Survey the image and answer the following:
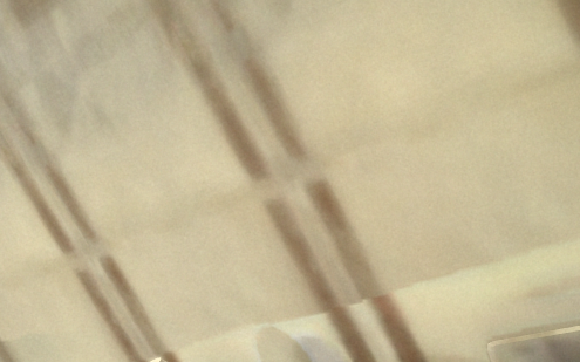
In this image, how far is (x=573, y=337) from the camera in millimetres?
276

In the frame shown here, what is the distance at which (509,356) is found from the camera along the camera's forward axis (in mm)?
294

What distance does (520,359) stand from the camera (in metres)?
0.291

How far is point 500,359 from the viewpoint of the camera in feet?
0.972

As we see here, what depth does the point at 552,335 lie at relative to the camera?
0.280 metres
